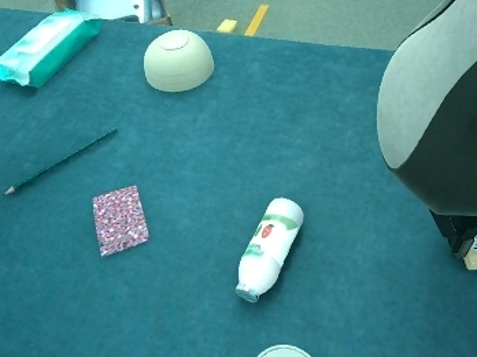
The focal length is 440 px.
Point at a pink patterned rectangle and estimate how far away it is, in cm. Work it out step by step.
Pixel: (108, 209)
Edge pixels: (96, 227), (143, 215)
Span in pixels = √((143 − 96)² + (227 − 215)²) = 49 px
Actual span ≈ 5.7 cm
Distance from the camera = focal length × actual span / span in pixels = 440 × 5.7 / 49 = 51.2 cm
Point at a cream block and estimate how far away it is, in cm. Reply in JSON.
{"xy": [476, 260], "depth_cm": 42.4}
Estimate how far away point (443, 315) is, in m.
0.41
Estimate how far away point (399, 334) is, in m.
0.40
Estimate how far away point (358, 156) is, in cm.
54.8
